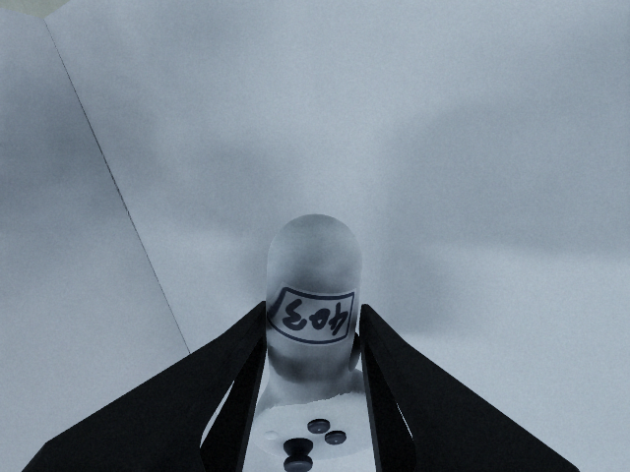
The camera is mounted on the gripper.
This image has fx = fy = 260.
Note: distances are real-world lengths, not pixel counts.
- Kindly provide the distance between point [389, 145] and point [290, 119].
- approximately 57 mm
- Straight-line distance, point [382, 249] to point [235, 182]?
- approximately 107 mm
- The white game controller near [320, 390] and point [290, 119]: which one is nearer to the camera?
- the white game controller near [320, 390]
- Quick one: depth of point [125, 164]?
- approximately 210 mm
